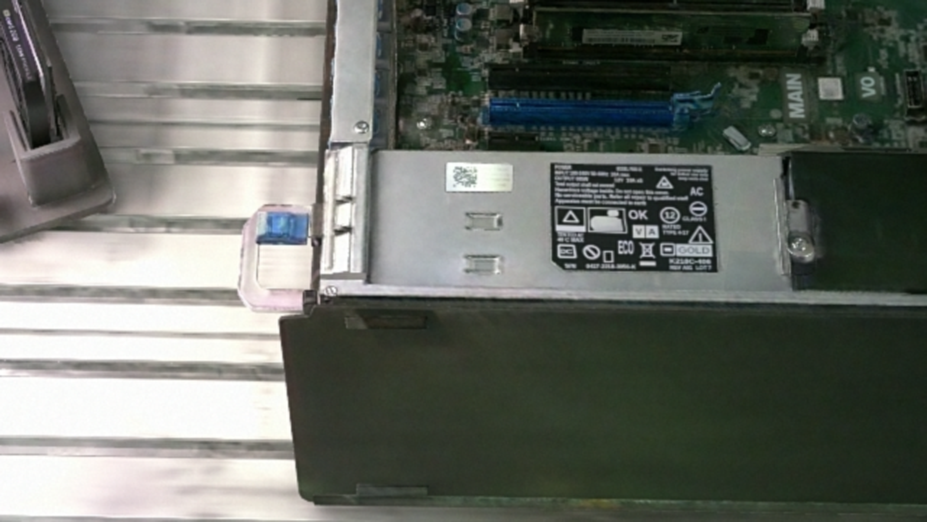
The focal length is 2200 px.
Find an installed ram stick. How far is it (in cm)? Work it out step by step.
Position in the image: (626, 34)
Edge pixels: (535, 28), (802, 33)
Apparent span = √((802 - 535)² + (33 - 28)²) = 267 px
Physical span ≈ 12.9 cm
Depth = focal length × physical span / apparent span = 2200 × 12.9 / 267 = 106.3 cm
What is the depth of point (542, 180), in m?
0.867
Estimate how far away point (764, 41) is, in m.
1.071
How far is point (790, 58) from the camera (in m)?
1.079
